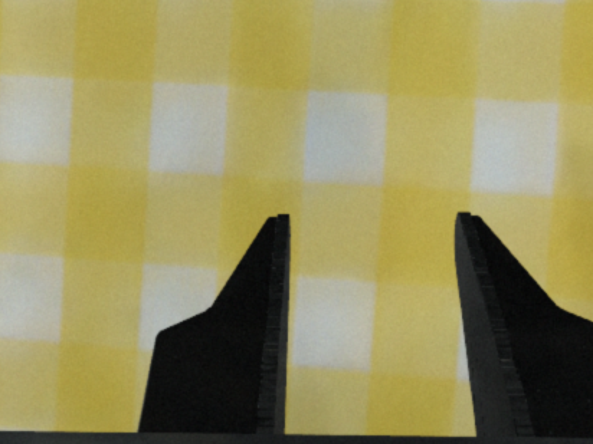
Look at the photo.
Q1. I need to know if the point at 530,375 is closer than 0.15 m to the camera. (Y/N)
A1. Y

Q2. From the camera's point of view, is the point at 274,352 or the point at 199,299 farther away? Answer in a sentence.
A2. The point at 199,299 is farther.

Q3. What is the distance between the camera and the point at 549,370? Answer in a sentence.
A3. I'd estimate 0.108 m.

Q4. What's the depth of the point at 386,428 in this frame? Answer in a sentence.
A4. That's 0.334 m.

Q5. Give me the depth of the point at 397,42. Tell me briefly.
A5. Looks like 0.322 m.

